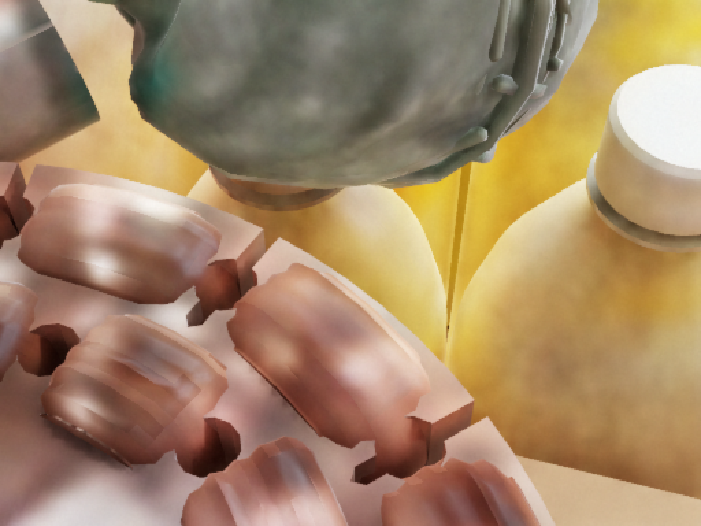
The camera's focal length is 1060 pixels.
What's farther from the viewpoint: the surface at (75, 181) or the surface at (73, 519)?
The surface at (75, 181)

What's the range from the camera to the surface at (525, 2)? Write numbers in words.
Six inches

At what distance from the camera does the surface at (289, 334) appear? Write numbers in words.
Four inches

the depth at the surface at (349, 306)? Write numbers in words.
Four inches

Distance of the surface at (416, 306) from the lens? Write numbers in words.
Ten inches

